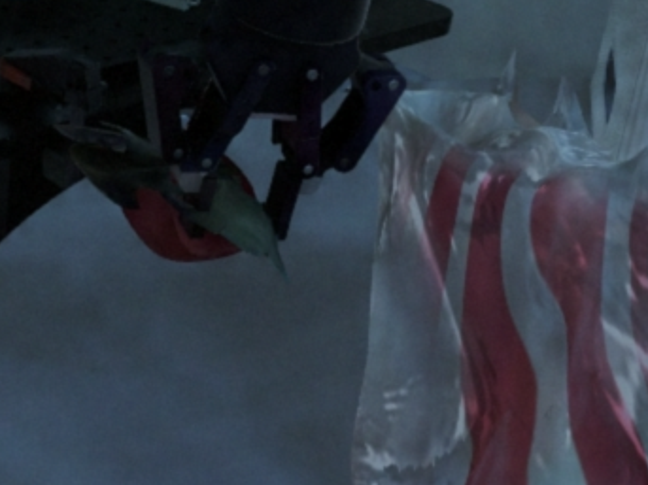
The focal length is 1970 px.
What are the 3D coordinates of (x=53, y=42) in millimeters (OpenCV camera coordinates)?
(-201, -149, 1467)

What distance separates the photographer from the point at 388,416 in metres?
0.983

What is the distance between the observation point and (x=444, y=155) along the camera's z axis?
1.011m

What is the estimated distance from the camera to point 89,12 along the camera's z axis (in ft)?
5.030

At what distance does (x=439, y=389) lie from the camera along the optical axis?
972 mm

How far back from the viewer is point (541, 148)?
993 millimetres

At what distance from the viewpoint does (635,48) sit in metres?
1.281

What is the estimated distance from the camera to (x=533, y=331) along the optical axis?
952 millimetres

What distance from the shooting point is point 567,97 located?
1065mm
